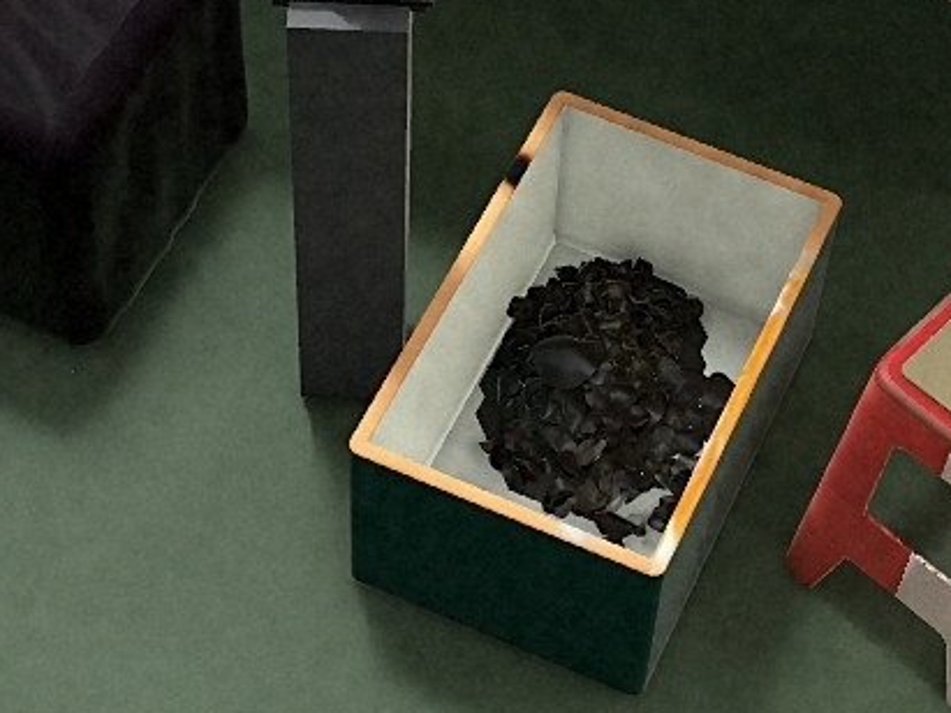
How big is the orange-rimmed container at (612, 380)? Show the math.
Physical span ≈ 71.3 cm
Opposite edges: (468, 626), (698, 141)
Apparent span = √((698 − 468)² + (626 − 141)²) = 537 px
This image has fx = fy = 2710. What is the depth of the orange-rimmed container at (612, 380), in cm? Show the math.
Distance = focal length × physical span / apparent span = 2710 × 71.3 / 537 = 359.8 cm
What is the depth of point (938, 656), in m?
3.56
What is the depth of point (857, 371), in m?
3.82
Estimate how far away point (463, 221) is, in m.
3.93
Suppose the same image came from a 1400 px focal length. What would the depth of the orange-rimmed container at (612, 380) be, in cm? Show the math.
Distance = focal length × physical span / apparent span = 1400 × 71.3 / 537 = 185.9 cm
